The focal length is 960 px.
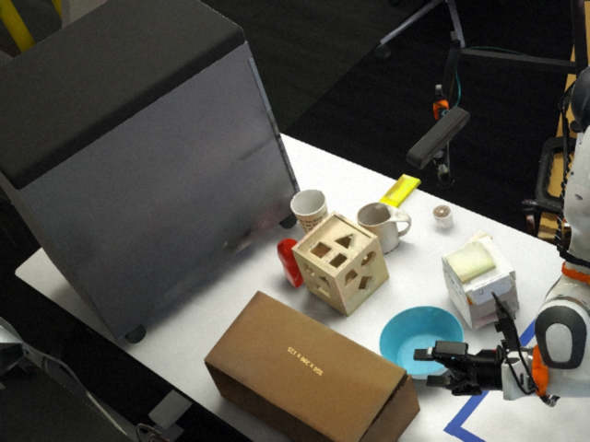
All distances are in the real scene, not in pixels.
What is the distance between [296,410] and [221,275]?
56.9cm

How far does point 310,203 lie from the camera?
7.691 feet

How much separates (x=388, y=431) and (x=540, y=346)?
1.268ft

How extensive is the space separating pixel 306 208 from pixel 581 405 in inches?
31.87

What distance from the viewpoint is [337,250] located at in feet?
7.005

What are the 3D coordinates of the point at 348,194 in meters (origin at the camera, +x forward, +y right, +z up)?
(2.449, 0.135, 0.067)

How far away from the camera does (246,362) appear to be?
198.6 centimetres

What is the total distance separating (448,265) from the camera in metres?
2.025

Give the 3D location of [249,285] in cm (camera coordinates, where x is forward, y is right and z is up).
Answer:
(231.8, -11.0, -15.6)

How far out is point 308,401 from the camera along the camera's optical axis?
188.3cm

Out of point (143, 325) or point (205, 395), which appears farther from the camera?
point (143, 325)

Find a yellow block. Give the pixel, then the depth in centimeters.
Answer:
[405,191], 238.8 centimeters

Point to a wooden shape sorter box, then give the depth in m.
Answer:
[340, 294], 2.119 m

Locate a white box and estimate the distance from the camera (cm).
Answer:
(507, 292), 202.6 cm

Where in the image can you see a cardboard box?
[263,375]

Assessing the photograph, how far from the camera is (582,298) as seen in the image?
167.7 centimetres

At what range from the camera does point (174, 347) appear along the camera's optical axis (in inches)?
88.31

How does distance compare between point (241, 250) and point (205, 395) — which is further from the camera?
point (241, 250)

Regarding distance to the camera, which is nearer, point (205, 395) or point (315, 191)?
point (205, 395)

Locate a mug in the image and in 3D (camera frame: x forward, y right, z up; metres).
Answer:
[369,215], at (2.281, 0.176, 0.014)

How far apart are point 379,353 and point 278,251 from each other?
0.337 m

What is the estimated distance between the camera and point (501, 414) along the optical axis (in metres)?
1.907
